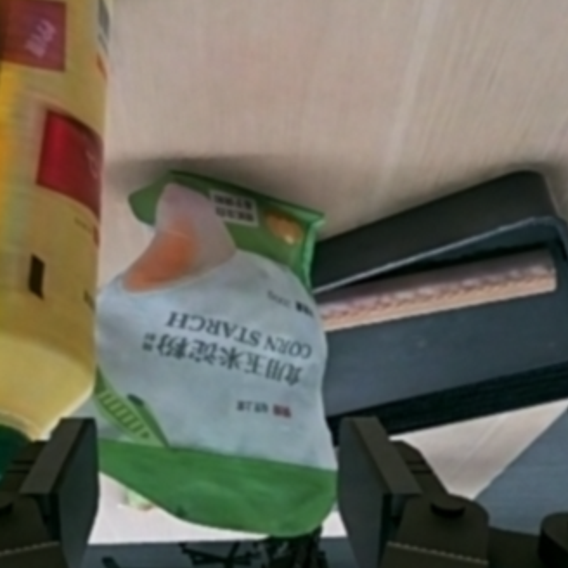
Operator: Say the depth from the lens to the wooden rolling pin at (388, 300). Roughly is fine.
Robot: 0.50 m
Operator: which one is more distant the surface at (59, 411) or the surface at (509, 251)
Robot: The surface at (509, 251)
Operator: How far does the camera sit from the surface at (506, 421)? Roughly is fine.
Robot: 0.79 m
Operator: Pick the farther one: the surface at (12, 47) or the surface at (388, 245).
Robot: The surface at (388, 245)
